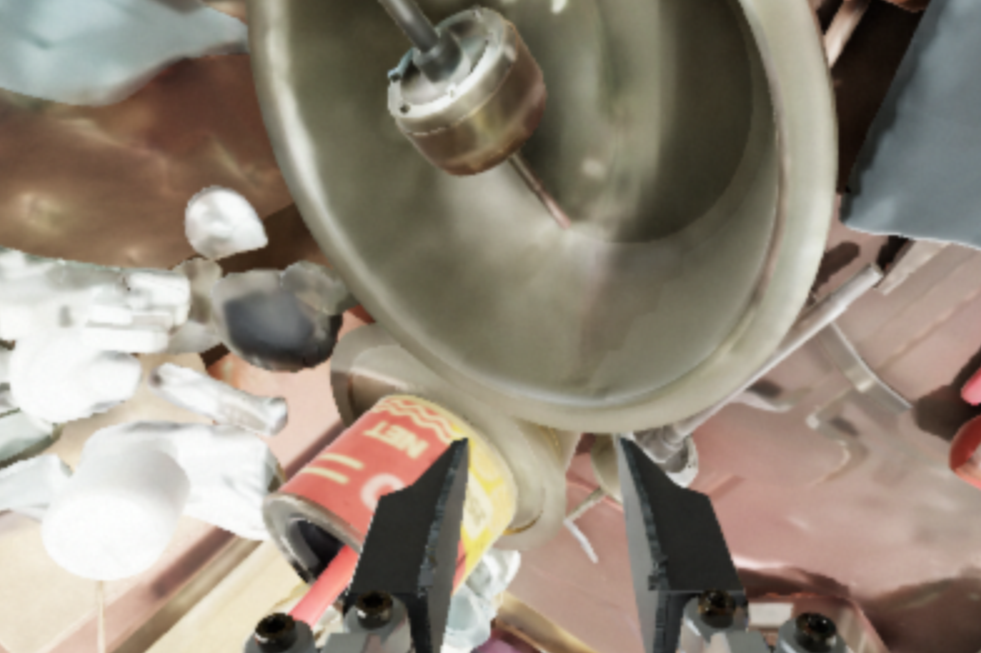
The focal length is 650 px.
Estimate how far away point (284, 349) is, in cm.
32.8
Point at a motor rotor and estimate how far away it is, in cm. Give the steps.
Location: (466, 108)
Edge pixels: (390, 85), (517, 32)
Apparent size = √((517 − 390)² + (85 − 32)²) = 138 px
Real size ≈ 4.4 cm
Distance = focal length × real size / apparent size = 650 × 4.4 / 138 = 20.7 cm
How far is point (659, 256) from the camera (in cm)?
25.0
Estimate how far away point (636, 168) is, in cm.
24.0
